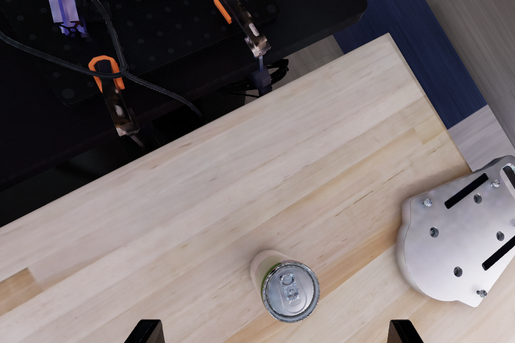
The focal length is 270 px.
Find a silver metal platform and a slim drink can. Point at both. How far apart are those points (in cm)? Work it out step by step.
Silver metal platform: at (472, 224), depth ≈ 41.6 cm
Slim drink can: at (295, 287), depth ≈ 23.7 cm
Offset in the image plane ≈ 28.5 cm
Depth offset = 41.6 - 23.7 = 17.9 cm
Distance = √(offset in the image plane² + depth offset²) = √(28.5² + 17.9²) = 33.7 cm
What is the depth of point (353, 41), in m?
1.30
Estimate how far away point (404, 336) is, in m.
0.09
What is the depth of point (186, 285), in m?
0.34
